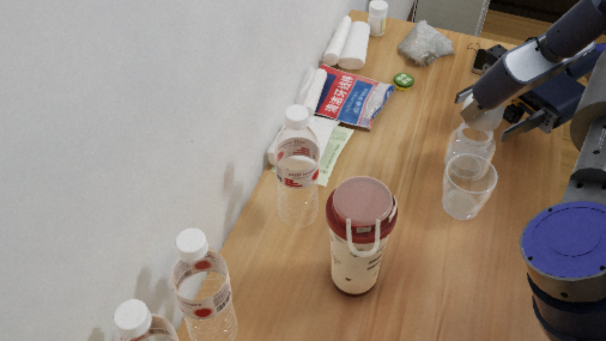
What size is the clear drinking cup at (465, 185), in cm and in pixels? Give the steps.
True size ~ 10.2 cm
Edges: (451, 215), (480, 156)
Size in the image = sqrt((480 - 451)**2 + (215 - 156)**2) = 66 px
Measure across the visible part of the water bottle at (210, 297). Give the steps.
True size ~ 5.9 cm
Edges: (178, 306), (231, 292)
Size in the image = sqrt((231 - 178)**2 + (306 - 292)**2) = 55 px
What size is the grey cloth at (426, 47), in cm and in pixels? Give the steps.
True size ~ 8.4 cm
Edges: (408, 33), (439, 57)
Size in the image = sqrt((439 - 408)**2 + (57 - 33)**2) = 39 px
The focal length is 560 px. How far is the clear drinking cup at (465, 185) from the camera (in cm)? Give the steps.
Distance from the camera = focal length * true size / size in the image = 560 * 10.2 / 66 = 86.5 cm
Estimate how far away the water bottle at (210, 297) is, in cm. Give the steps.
Distance from the camera = focal length * true size / size in the image = 560 * 5.9 / 55 = 60.1 cm
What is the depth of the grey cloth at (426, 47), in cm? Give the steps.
Distance from the camera = focal length * true size / size in the image = 560 * 8.4 / 39 = 120.6 cm
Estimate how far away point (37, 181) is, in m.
0.41
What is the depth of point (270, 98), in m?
0.88
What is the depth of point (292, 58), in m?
0.95
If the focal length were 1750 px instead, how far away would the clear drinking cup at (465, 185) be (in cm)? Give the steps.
Distance from the camera = focal length * true size / size in the image = 1750 * 10.2 / 66 = 270.5 cm
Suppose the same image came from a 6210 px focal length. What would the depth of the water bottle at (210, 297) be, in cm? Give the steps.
Distance from the camera = focal length * true size / size in the image = 6210 * 5.9 / 55 = 666.2 cm
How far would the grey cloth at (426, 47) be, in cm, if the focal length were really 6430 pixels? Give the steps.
Distance from the camera = focal length * true size / size in the image = 6430 * 8.4 / 39 = 1384.9 cm
